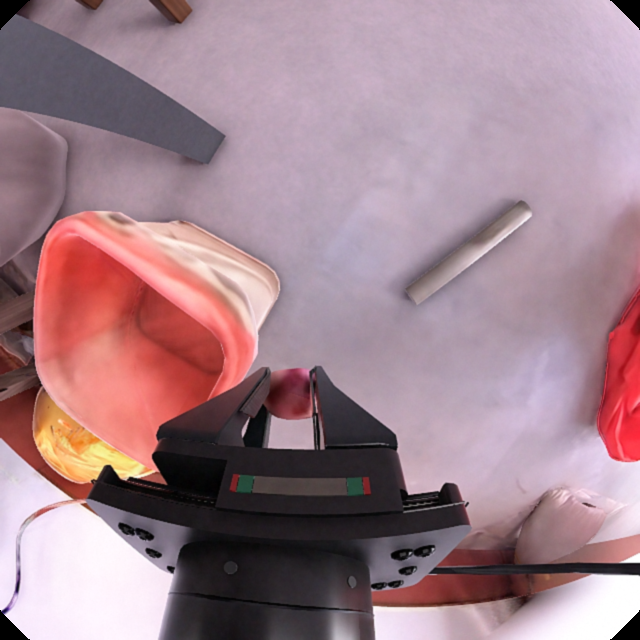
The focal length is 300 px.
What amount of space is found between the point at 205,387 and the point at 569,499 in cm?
91.7

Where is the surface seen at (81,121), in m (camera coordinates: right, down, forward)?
(-0.143, -0.119, 0.109)

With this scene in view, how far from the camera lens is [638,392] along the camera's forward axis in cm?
31.2

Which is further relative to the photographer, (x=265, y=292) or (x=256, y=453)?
(x=265, y=292)

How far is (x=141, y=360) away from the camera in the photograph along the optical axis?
32.9 centimetres

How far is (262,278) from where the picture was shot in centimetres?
31.2

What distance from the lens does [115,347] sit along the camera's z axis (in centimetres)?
31.5

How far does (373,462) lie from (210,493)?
0.051 meters

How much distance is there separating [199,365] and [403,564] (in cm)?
36.9

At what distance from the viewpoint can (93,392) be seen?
0.251m

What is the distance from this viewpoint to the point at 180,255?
198 millimetres

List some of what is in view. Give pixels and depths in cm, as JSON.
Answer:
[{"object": "cable", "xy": [56, 505], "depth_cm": 23.6}, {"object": "square bin", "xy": [132, 331], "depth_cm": 35.0}, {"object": "grey tube", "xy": [422, 283], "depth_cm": 33.8}]

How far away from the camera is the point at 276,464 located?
6.9 cm

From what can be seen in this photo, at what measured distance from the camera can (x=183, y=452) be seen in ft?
0.228

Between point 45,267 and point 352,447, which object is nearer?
point 352,447

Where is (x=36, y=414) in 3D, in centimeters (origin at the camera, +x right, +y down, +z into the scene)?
(-42.3, 14.1, 28.4)

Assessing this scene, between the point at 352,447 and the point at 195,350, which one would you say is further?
the point at 195,350

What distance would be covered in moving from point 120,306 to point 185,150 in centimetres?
20.1
